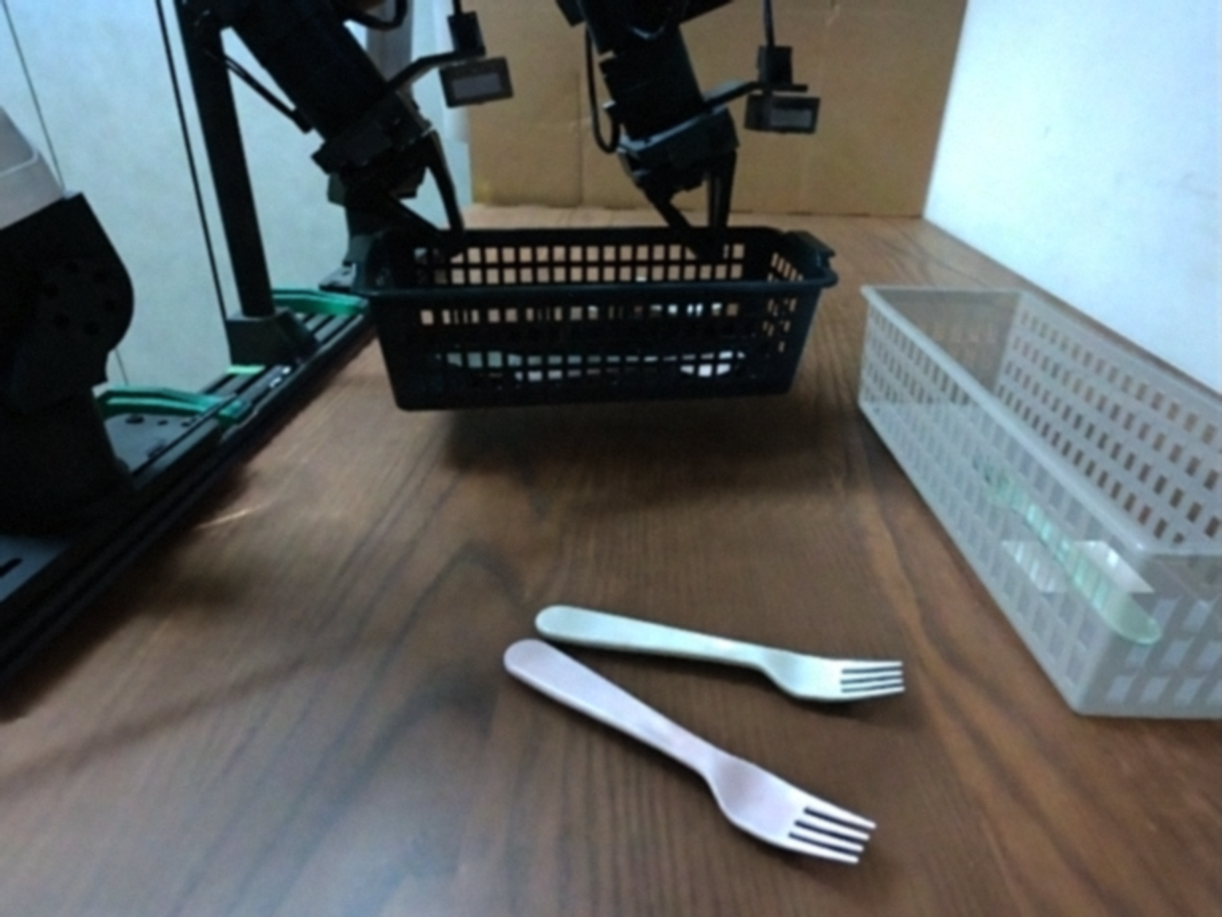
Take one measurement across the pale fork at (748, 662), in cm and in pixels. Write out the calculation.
Actual size ≈ 15.8 cm
Edge pixels: (536, 627), (903, 689)
Size in the image = sqrt((903 - 536)^2 + (689 - 627)^2) = 372 px
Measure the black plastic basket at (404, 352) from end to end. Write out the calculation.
Actual size ≈ 26.9 cm
Edge pixels: (372, 321), (816, 312)
Size in the image = sqrt((816 - 372)^2 + (321 - 312)^2) = 444 px
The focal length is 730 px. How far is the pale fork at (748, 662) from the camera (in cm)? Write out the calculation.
Depth = focal length * actual size / size in the image = 730 * 15.8 / 372 = 31.0 cm
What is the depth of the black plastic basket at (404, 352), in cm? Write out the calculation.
Depth = focal length * actual size / size in the image = 730 * 26.9 / 444 = 44.2 cm
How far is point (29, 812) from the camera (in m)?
0.259
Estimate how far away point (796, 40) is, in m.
1.167
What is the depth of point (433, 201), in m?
1.342
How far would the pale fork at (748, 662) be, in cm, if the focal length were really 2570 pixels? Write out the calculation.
Depth = focal length * actual size / size in the image = 2570 * 15.8 / 372 = 109.2 cm
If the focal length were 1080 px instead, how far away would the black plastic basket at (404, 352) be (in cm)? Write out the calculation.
Depth = focal length * actual size / size in the image = 1080 * 26.9 / 444 = 65.4 cm
